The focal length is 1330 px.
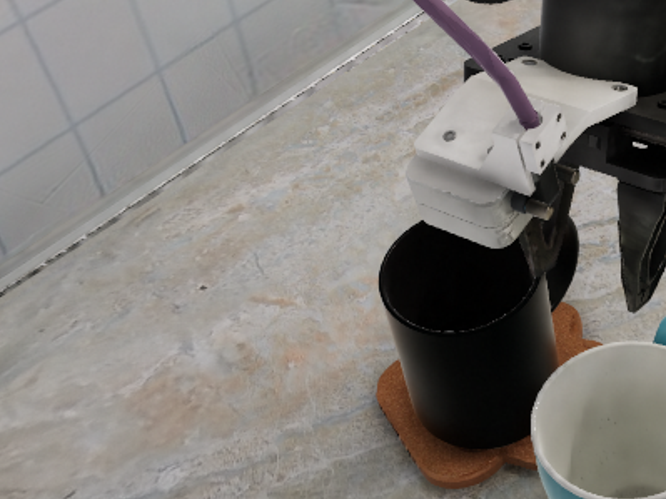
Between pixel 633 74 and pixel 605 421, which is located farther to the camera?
pixel 605 421

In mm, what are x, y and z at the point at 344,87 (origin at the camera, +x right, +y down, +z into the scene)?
(8, -111, 914)

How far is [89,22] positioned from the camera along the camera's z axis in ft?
2.896

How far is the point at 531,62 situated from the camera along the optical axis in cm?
50.9

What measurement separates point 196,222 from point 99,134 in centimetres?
12.5

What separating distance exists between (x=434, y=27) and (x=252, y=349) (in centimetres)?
29.7

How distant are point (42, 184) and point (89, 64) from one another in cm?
9.0

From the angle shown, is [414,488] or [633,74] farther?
[414,488]

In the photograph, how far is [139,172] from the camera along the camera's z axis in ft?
3.186

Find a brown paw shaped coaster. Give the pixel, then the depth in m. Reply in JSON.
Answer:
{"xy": [389, 396], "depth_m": 0.717}

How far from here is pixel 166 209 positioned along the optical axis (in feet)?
2.850

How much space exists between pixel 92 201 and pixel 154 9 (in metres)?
0.146

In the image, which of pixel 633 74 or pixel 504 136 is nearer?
pixel 504 136

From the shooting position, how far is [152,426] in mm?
749

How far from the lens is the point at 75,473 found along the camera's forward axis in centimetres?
73.9

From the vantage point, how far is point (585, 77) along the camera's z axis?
1.621 feet

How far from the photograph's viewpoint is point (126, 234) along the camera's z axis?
861mm

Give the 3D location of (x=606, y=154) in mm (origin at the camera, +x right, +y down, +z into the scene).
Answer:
(103, -36, 494)
